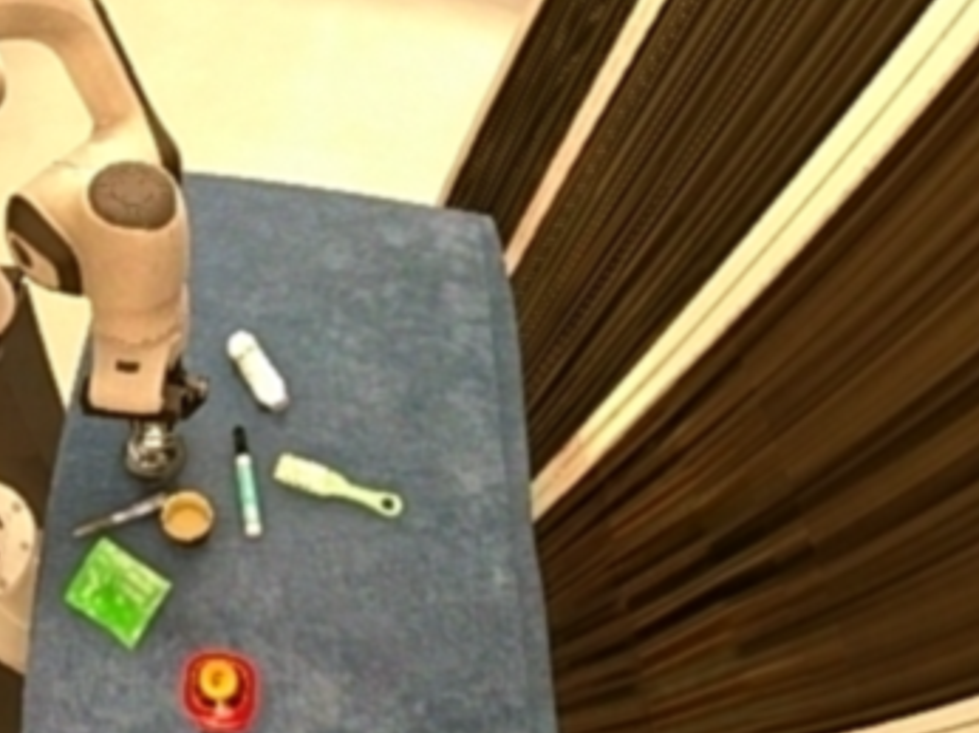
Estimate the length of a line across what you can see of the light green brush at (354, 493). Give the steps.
Actual span ≈ 16.7 cm
Endpoints: (277, 464), (401, 511)
Span in the image = √((401 - 277)² + (511 - 464)²) = 133 px
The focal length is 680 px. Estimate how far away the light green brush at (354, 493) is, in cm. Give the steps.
Depth = focal length · actual span / span in the image = 680 · 16.7 / 133 = 85.4 cm
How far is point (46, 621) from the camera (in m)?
0.641
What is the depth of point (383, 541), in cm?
82.9
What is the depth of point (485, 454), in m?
0.942
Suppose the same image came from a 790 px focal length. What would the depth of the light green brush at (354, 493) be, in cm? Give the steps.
Depth = focal length · actual span / span in the image = 790 · 16.7 / 133 = 99.2 cm
